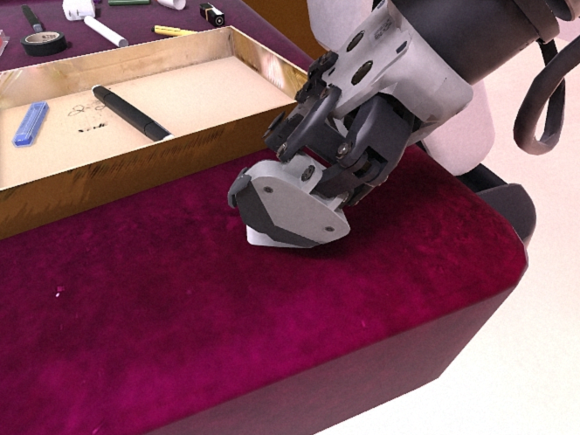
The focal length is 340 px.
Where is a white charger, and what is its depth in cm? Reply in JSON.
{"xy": [71, 7], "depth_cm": 58.9}
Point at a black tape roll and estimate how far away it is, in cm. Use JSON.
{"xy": [43, 47], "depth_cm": 47.5}
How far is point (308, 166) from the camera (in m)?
0.160
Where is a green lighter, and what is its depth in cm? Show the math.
Position in the image: (129, 2)
Edges: (108, 2), (151, 0)
Apparent span = √((151 - 108)² + (2 - 0)²) = 43 px
Real span ≈ 8.2 cm
Depth = focal length × real span / apparent span = 340 × 8.2 / 43 = 64.8 cm
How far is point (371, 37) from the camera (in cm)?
15.8
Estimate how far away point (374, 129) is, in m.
0.135
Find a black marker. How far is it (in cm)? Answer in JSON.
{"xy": [138, 115], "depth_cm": 32.5}
